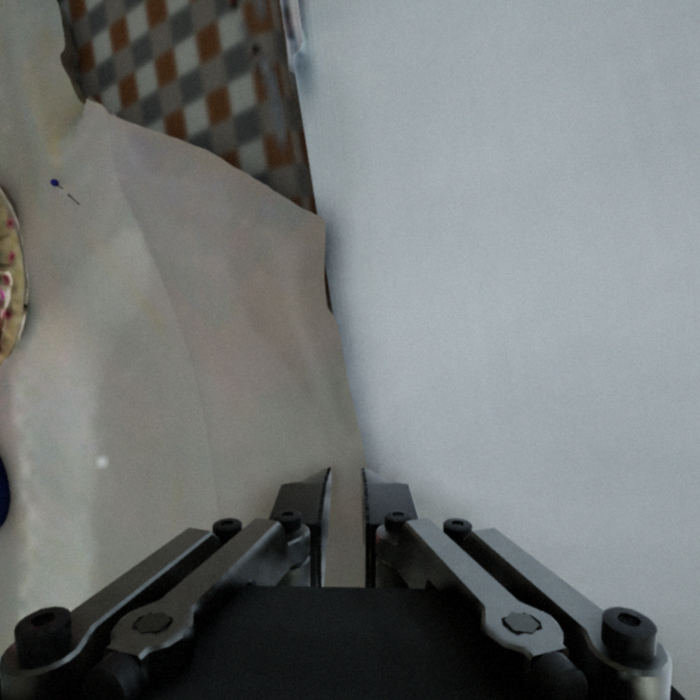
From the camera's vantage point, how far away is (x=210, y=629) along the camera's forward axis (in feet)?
0.262

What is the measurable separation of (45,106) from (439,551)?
0.962 feet

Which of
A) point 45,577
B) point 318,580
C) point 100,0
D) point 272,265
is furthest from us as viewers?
point 45,577

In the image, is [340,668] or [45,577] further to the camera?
[45,577]

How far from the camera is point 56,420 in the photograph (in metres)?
0.298

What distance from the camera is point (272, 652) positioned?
2.96 inches

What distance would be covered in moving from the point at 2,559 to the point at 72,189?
227 millimetres

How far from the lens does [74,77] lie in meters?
0.287

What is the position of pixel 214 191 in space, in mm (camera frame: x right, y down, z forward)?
(-57, -67, 213)

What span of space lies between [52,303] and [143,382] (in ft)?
0.211

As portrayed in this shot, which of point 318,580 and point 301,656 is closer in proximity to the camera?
point 301,656

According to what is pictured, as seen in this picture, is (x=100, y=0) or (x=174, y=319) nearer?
(x=174, y=319)

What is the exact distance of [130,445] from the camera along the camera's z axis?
29.4cm

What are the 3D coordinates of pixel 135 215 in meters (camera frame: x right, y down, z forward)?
(-0.098, -0.061, 0.231)

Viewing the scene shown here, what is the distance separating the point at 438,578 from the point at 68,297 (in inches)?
9.85

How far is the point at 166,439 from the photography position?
27.1 cm

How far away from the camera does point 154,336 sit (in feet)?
0.847

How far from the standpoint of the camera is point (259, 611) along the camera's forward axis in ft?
0.278

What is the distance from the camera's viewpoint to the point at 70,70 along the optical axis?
282mm

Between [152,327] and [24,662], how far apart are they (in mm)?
207

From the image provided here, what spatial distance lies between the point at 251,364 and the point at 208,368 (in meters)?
0.032

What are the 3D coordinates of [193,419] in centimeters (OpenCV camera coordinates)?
(-8.0, 3.6, 26.0)

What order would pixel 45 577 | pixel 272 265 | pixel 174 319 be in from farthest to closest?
pixel 45 577 > pixel 174 319 > pixel 272 265
